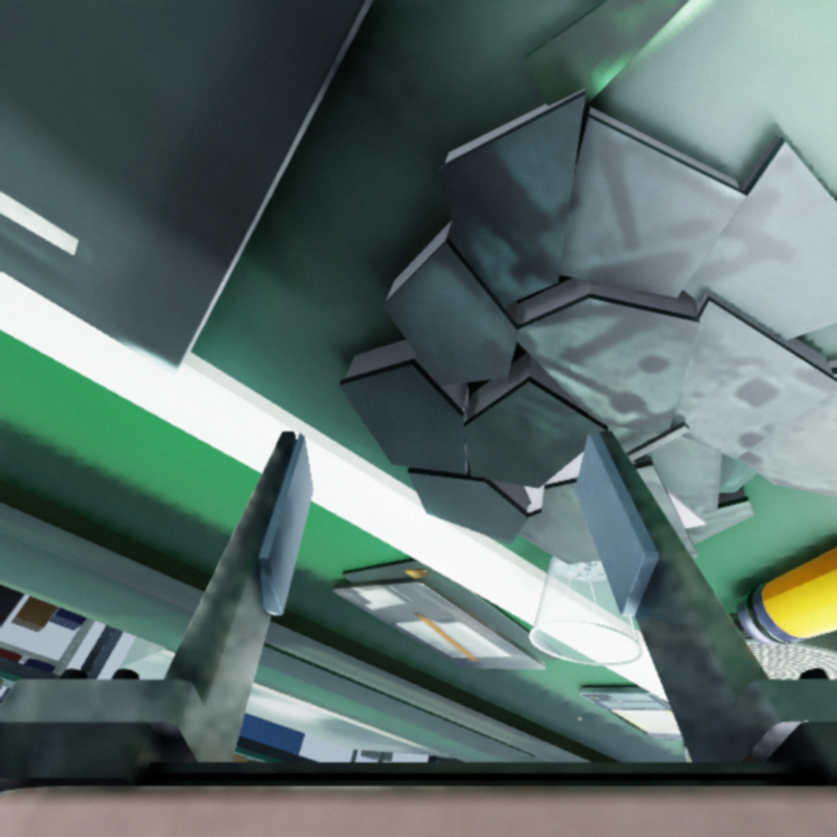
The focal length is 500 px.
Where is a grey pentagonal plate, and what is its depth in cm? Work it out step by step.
Position in the image: (632, 202)
Edges: (603, 283), (668, 153)
Apparent size = sqrt((668 - 603)^2 + (283 - 153)^2) = 145 px
Physical size: about 3.9 cm
Depth = focal length * physical size / apparent size = 500 * 3.9 / 145 = 13.4 cm
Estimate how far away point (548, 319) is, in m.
0.165
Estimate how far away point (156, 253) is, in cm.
18.1
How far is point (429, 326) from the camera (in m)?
0.177
